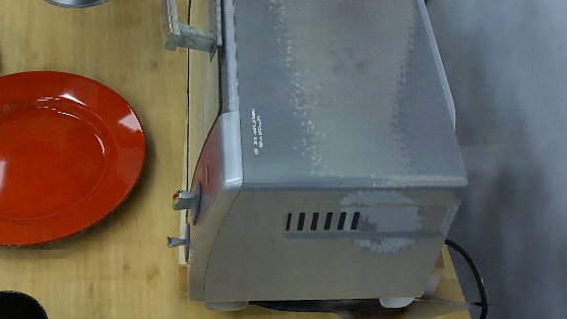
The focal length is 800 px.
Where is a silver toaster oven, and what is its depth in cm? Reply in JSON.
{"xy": [316, 169], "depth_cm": 62.4}
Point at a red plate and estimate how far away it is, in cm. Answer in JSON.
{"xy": [49, 135], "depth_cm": 94.8}
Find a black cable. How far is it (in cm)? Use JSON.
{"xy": [483, 318], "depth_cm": 85.5}
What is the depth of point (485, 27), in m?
1.21
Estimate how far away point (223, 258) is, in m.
0.69
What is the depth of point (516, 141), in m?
1.14
